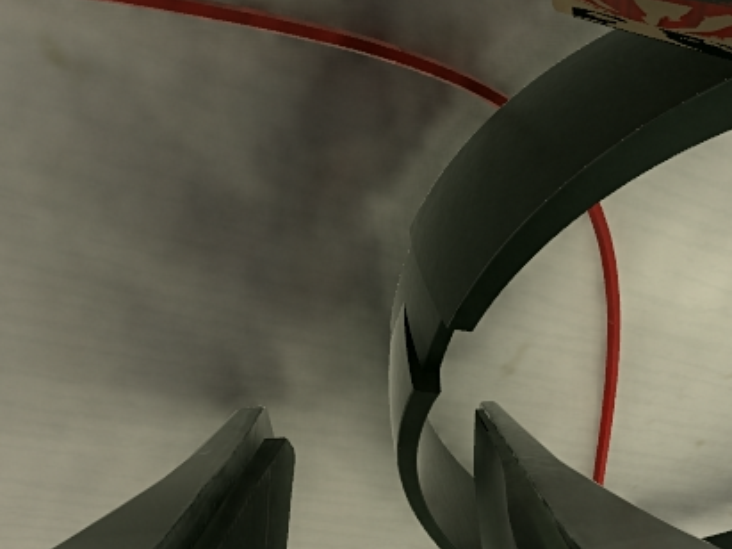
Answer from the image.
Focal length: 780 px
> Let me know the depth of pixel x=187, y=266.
131mm
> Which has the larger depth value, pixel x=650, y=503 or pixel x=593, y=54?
Pixel x=650, y=503
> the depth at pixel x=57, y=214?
121mm
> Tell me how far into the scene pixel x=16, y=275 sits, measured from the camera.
126mm
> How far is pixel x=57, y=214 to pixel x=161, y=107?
24mm
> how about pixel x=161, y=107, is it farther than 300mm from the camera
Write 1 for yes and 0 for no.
0
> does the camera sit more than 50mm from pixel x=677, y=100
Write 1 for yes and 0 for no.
1
